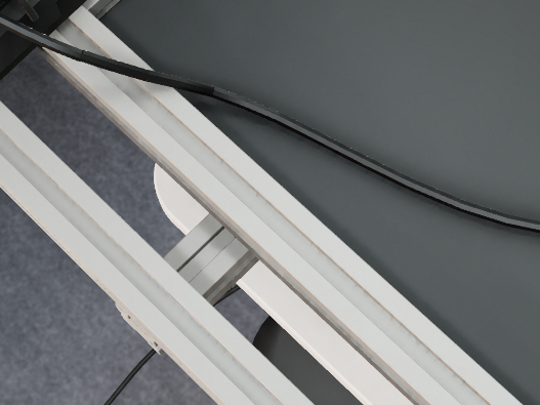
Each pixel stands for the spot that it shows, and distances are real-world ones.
Euclidean point <371, 374>–point <225, 365> ... 13.4 inches
depth reading for point <225, 365> ... 22.4 inches
range to point <494, 325> ... 23.2 inches
more distant: point <371, 374> or point <398, 159> ... Point <371, 374>
point <266, 87> range from camera ... 25.3 inches
point <398, 159> distance from point <494, 325> ... 4.0 inches
point <177, 260> distance from lens ... 24.2 inches
Euclidean point <266, 87>–point <77, 50> ... 4.3 inches
